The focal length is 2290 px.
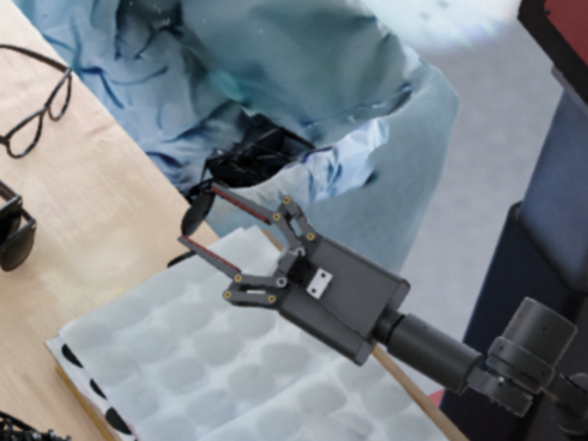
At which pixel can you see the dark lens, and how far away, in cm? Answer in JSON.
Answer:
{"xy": [191, 217], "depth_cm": 232.2}

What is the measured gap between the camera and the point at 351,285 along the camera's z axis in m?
2.263

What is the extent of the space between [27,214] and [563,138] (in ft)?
2.083

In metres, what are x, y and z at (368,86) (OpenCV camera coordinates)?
(0.102, -0.183, 3.140)

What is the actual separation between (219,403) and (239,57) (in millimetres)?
900

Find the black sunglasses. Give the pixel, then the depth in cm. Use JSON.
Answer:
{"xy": [10, 259], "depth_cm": 268.2}

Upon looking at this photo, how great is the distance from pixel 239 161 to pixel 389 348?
94.3 centimetres

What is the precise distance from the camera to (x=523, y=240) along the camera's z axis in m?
2.821

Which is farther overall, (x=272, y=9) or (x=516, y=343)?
(x=272, y=9)

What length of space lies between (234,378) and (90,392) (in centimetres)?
16.3

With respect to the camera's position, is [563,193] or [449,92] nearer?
[563,193]

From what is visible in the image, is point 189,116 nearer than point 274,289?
No

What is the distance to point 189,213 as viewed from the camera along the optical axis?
7.600 feet

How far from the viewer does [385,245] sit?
122.74 inches

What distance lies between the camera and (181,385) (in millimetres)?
2565

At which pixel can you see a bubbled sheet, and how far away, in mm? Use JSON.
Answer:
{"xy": [303, 421], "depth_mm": 2559}

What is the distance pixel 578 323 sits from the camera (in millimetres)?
2819

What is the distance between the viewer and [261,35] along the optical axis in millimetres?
3280

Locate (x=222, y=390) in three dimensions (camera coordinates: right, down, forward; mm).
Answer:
(-81, 191, 2569)

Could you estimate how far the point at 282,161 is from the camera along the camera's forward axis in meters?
3.231
